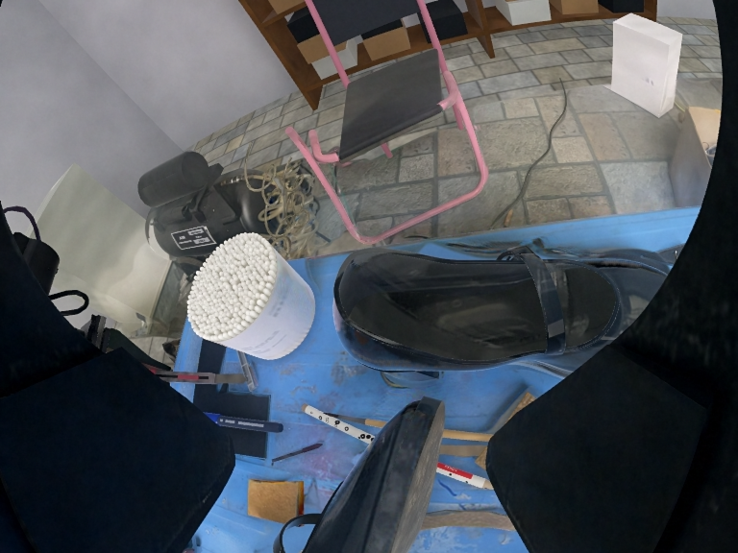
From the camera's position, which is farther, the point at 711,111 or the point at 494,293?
the point at 711,111

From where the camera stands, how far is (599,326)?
0.203 m

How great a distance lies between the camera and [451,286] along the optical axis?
23.0 centimetres

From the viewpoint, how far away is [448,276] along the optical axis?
0.226m

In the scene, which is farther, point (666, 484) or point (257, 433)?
point (257, 433)

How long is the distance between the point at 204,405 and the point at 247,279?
0.537ft

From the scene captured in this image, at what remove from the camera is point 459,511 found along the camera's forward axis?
7.52 inches

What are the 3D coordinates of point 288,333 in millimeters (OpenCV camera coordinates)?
(-69, 49, 287)

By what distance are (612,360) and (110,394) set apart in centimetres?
7.4

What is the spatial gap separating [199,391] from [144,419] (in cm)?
33.1

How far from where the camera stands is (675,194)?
69.9cm

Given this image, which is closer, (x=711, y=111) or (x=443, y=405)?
(x=443, y=405)

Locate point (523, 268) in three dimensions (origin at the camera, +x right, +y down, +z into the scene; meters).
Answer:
(0.108, -0.006, 0.224)

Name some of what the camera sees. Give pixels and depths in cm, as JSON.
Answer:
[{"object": "long white strip", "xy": [359, 433], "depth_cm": 24.2}, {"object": "orange block", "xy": [282, 500], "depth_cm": 23.4}, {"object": "black shoe", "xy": [582, 311], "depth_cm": 21.3}]

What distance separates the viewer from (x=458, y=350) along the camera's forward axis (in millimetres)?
214

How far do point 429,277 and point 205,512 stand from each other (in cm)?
18.9

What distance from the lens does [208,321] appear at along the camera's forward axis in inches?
10.24

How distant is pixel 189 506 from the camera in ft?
0.188
